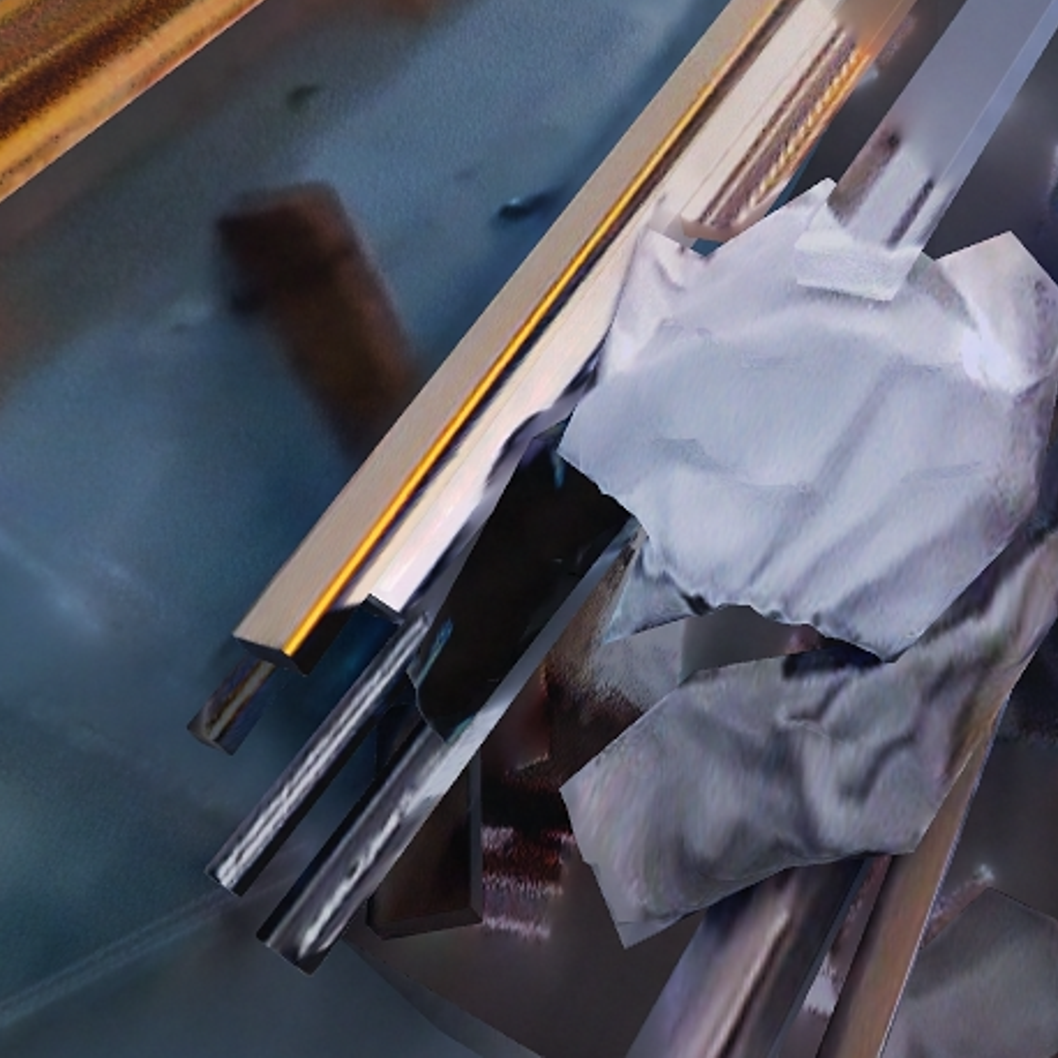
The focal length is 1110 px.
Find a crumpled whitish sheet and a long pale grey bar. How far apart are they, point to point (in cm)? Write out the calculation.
Crumpled whitish sheet: at (865, 525), depth ≈ 53.5 cm
Long pale grey bar: at (851, 248), depth ≈ 64.0 cm
Difference across the image ≈ 15.9 cm
Depth difference = 64.0 - 53.5 = 10.5 cm
Total distance = sqrt(difference across the image^2 + depth difference^2) = sqrt(15.9^2 + 10.5^2) = 19.1 cm
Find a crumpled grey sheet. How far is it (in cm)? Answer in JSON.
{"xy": [781, 775], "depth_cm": 50.2}
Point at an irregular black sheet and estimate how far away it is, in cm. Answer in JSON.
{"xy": [537, 557], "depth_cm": 63.9}
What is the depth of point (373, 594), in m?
0.65
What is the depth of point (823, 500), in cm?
54.7
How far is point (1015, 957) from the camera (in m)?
0.67
